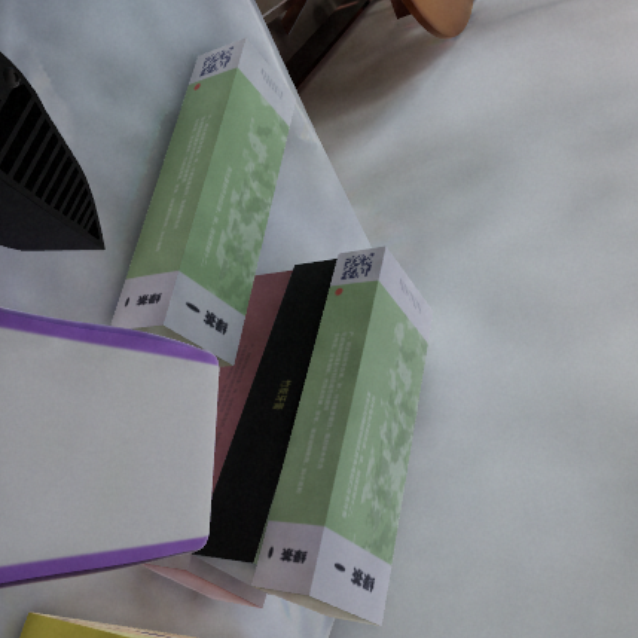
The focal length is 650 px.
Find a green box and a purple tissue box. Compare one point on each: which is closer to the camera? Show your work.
Green box: pixel (310, 567), depth ≈ 28.1 cm
Purple tissue box: pixel (119, 433), depth ≈ 18.3 cm
Compare the depths: 18.3 < 28.1
Closer: purple tissue box
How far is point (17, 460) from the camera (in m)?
0.156
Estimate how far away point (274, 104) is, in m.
0.400
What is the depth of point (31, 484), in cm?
15.9
